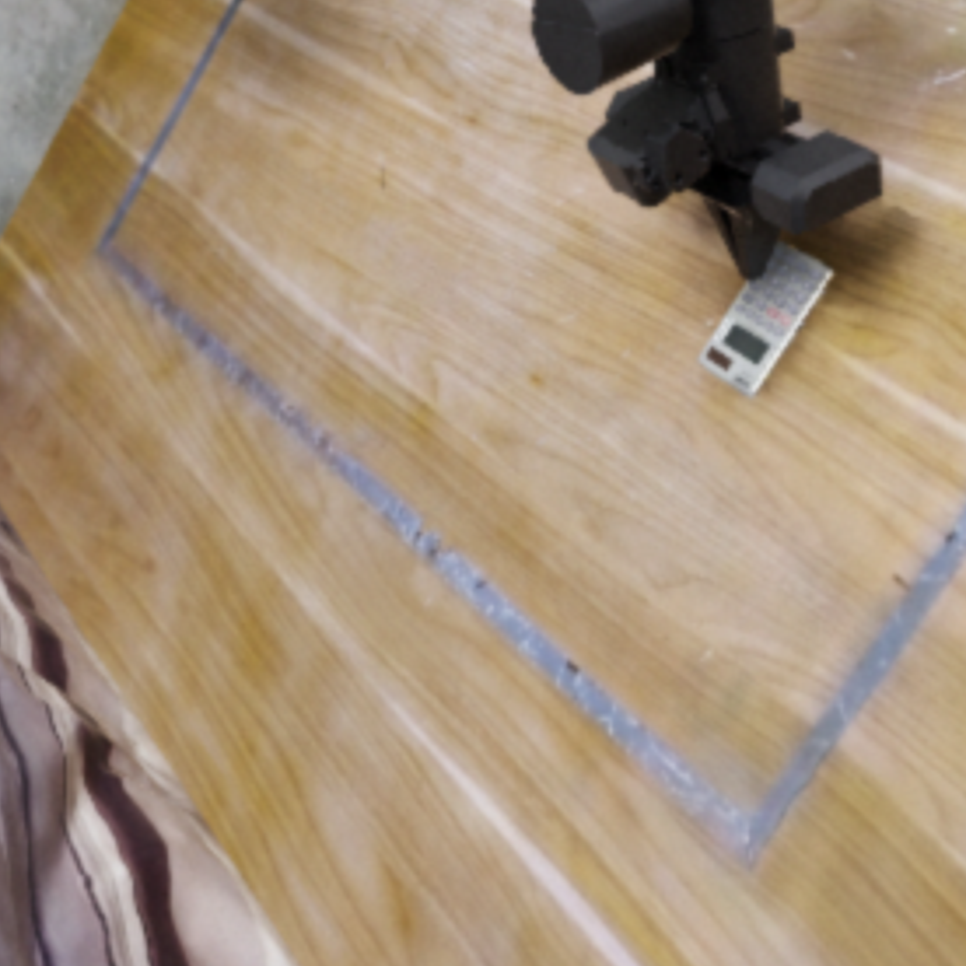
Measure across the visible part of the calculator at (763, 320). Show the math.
Real span ≈ 8.6 cm
Opposite edges: (724, 381), (806, 255)
Apparent span = √((806 - 724)² + (381 - 255)²) = 150 px
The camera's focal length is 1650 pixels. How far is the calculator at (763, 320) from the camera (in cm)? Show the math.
Depth = focal length · real span / apparent span = 1650 · 8.6 / 150 = 94.6 cm
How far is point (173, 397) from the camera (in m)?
1.432
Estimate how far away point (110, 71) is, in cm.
170.5
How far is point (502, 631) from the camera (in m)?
1.064
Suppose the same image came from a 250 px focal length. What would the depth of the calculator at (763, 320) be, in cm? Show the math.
Depth = focal length · real span / apparent span = 250 · 8.6 / 150 = 14.3 cm
